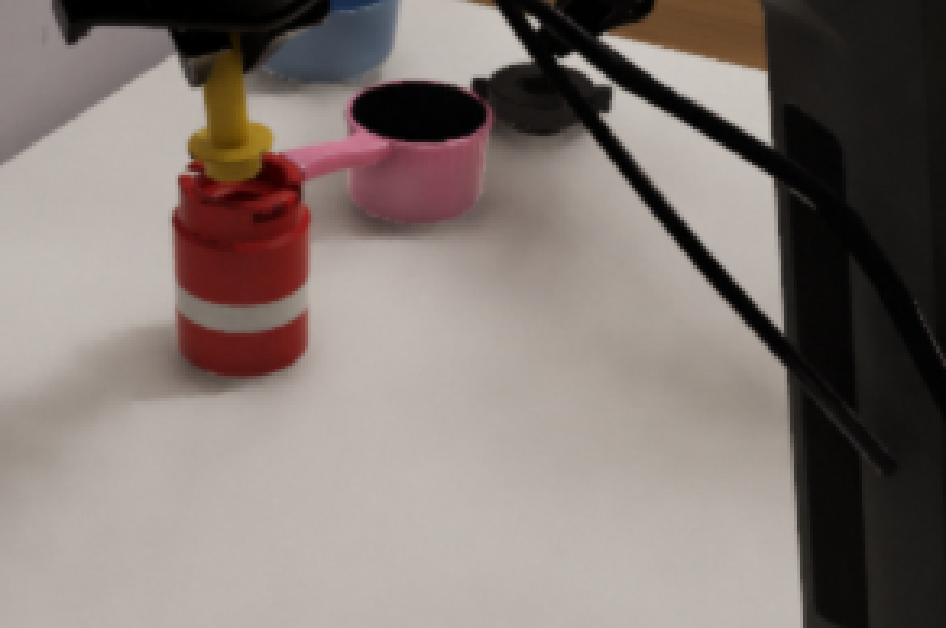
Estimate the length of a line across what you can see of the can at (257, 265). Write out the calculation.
Actual span ≈ 6.8 cm
Edge pixels: (175, 265), (311, 265)
Span in the image = 311 - 175 = 136 px
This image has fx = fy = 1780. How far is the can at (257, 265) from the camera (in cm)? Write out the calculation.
Depth = focal length × actual span / span in the image = 1780 × 6.8 / 136 = 89.0 cm
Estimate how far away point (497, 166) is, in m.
1.104
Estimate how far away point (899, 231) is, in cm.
35.2
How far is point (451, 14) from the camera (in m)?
1.294
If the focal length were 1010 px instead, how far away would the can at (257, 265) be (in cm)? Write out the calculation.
Depth = focal length × actual span / span in the image = 1010 × 6.8 / 136 = 50.5 cm
